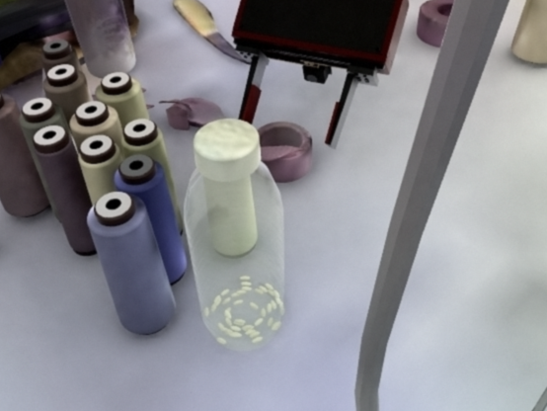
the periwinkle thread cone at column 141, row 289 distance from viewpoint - 0.403 m
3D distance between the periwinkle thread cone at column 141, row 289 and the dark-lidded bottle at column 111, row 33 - 0.386 m
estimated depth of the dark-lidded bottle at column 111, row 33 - 0.662 m
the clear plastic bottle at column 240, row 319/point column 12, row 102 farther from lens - point column 12, row 102
